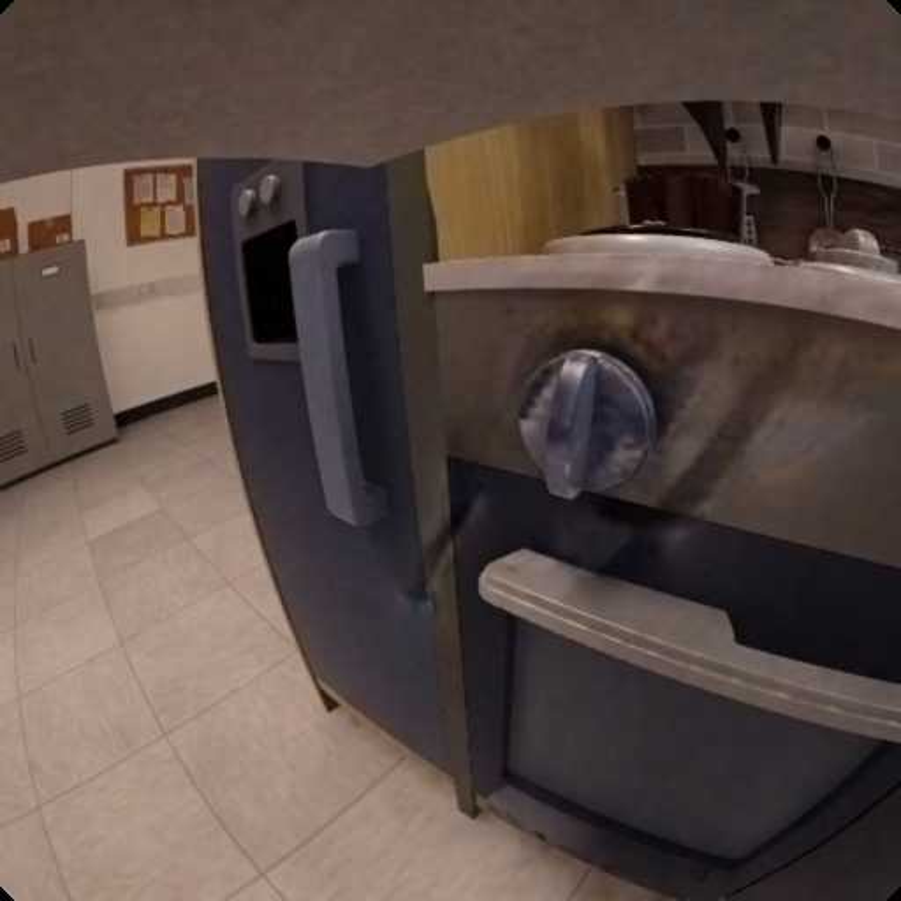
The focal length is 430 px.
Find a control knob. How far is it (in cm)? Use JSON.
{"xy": [585, 414], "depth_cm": 14.3}
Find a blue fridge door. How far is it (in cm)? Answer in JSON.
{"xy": [287, 351], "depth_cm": 27.5}
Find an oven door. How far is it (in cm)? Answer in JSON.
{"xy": [634, 734], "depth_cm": 21.4}
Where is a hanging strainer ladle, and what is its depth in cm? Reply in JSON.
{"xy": [824, 231], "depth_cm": 28.9}
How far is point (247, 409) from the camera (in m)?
0.356
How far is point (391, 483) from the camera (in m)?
0.254
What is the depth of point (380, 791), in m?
0.456
